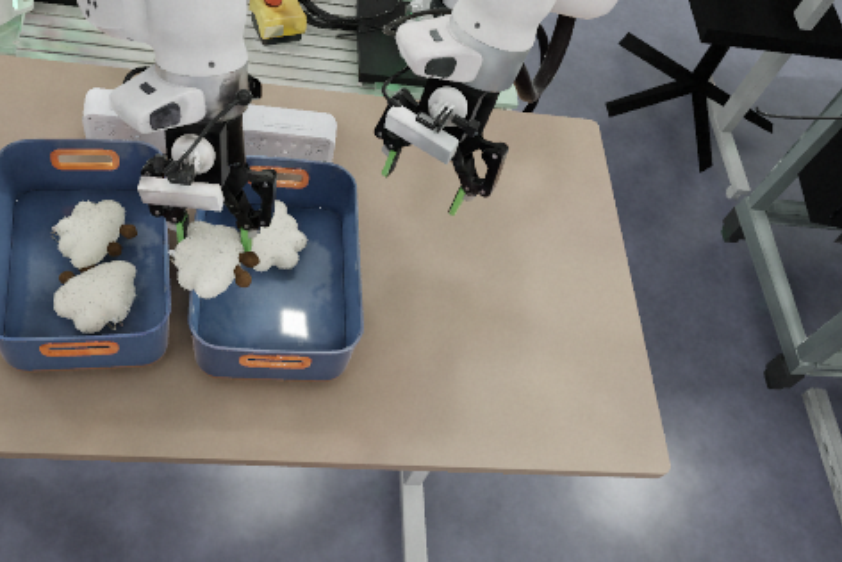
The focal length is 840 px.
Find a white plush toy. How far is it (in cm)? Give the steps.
Location: (211, 252)
Opposite edges: (178, 243), (251, 279)
Size in pixels = sqrt((251 - 178)^2 + (279 - 243)^2) = 81 px
True size ≈ 8.8 cm
Distance from the camera = focal length * true size / size in pixels = 840 * 8.8 / 81 = 91.3 cm
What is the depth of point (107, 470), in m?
1.823
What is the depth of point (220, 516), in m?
1.819
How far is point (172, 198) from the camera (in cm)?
78.9
